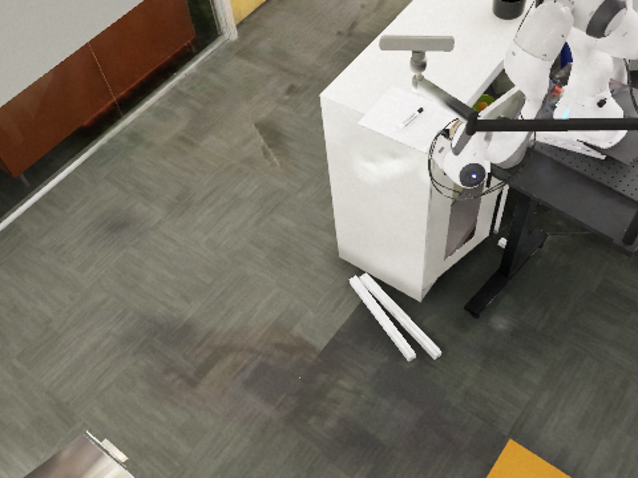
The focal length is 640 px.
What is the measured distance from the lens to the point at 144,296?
310.7 centimetres

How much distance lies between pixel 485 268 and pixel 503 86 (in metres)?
0.850

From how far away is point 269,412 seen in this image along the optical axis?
271.1 centimetres

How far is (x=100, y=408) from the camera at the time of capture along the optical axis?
2789mm

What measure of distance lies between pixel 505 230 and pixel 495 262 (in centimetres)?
19.8

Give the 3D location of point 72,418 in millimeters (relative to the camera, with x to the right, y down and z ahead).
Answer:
(-1083, 791, 2772)

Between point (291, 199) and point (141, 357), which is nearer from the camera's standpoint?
point (141, 357)

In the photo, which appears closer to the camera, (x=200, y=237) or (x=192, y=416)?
(x=192, y=416)

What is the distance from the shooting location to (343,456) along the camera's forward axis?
2578 mm

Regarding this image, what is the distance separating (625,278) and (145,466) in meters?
2.260

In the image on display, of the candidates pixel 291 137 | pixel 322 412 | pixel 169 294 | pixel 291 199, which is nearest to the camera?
pixel 322 412

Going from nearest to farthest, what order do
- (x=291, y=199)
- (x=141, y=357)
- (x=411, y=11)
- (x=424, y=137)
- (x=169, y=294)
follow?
(x=424, y=137), (x=411, y=11), (x=141, y=357), (x=169, y=294), (x=291, y=199)

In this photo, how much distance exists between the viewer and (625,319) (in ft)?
9.229

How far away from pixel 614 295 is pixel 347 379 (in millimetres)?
1251

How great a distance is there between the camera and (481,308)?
9.211 feet

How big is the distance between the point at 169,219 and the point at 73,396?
1.020m

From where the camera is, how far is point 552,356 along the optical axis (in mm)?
2744

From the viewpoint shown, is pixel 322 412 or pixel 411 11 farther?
pixel 322 412

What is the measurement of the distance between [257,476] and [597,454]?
1331mm

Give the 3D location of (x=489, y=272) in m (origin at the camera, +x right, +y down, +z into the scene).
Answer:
(0.798, 0.159, 3.009)

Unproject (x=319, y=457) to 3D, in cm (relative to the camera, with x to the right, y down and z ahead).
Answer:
(0.2, 88.5, 258.3)

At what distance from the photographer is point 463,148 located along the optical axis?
1.669 meters

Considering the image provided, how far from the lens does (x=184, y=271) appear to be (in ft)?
10.406
